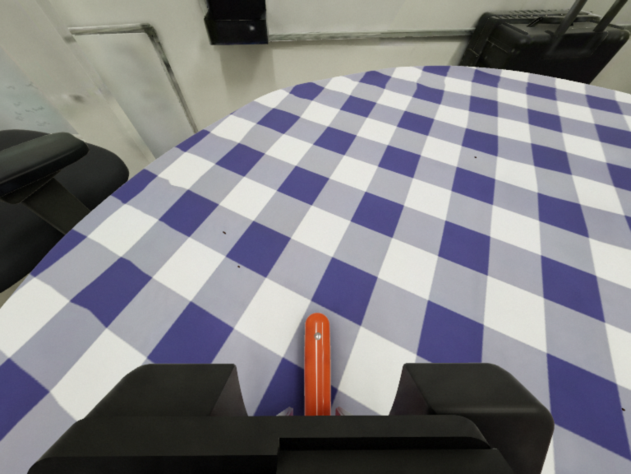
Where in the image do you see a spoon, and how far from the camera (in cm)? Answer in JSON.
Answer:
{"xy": [316, 363], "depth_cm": 14.9}

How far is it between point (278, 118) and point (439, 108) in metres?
0.23

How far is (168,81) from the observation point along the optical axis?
39.65 inches

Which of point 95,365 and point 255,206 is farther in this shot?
point 255,206

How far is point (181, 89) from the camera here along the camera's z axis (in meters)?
1.07

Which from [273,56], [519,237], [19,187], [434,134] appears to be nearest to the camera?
[519,237]

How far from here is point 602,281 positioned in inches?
7.73

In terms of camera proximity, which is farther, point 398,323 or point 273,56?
point 273,56

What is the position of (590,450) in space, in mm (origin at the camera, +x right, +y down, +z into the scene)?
(160, 124, 138)

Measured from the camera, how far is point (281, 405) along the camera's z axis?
5.83 inches

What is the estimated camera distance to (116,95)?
1.03 meters

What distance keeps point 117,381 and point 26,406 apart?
2.01 inches

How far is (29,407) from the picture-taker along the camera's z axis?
0.480ft

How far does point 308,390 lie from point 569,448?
156 mm

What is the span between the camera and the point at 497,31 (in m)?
0.88

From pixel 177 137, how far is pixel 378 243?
136.4cm

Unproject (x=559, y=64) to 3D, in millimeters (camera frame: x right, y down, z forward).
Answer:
(883, -624, 858)

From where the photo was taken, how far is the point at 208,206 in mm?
237
